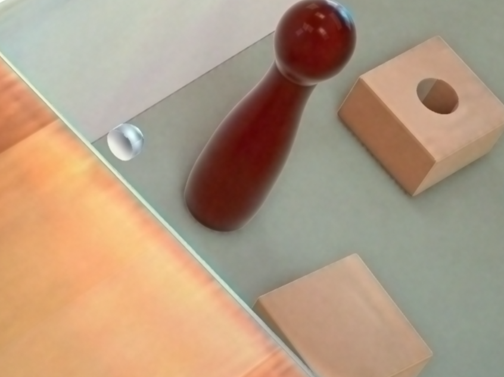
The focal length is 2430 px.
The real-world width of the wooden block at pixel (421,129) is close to 34 millimeters.
